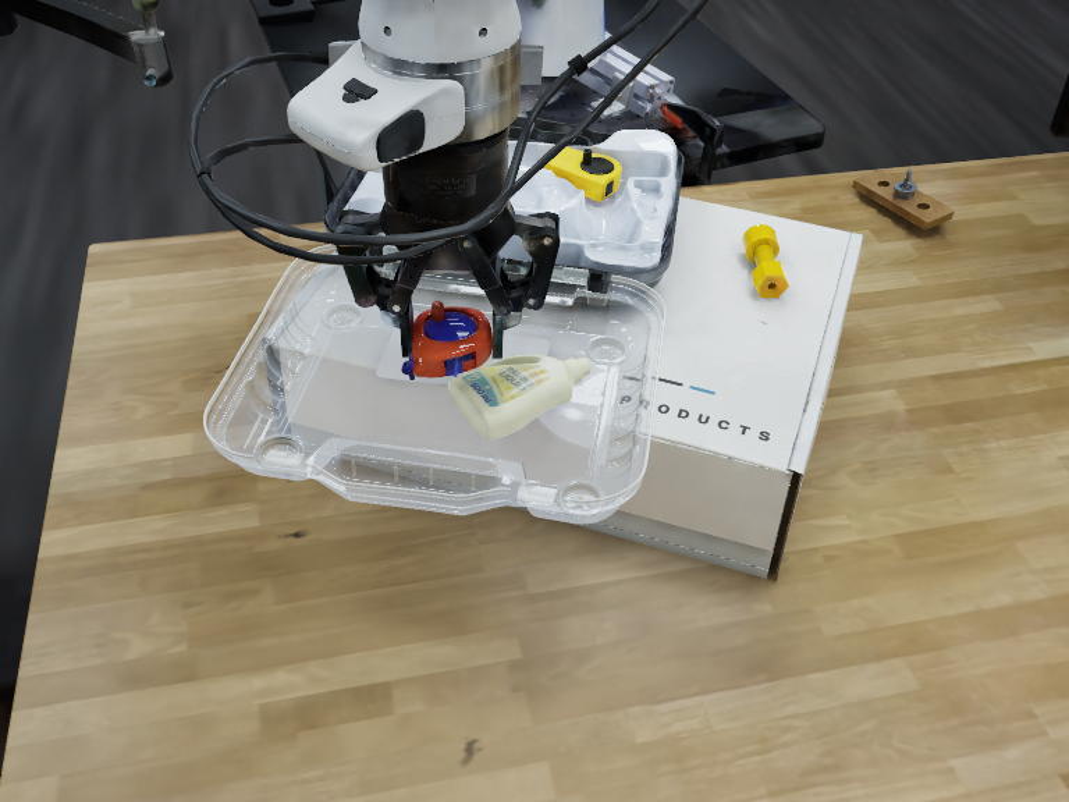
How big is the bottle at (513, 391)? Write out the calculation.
Real span ≈ 9.8 cm
Opposite edges: (463, 413), (588, 360)
Apparent span = √((588 − 463)² + (413 − 360)²) = 136 px
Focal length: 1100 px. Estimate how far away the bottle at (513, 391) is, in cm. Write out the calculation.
Depth = focal length × real span / apparent span = 1100 × 9.8 / 136 = 79.3 cm
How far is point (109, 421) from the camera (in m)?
0.937
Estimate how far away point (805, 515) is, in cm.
87.4
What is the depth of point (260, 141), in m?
0.621
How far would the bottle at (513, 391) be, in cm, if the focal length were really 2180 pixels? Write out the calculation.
Depth = focal length × real span / apparent span = 2180 × 9.8 / 136 = 157.1 cm
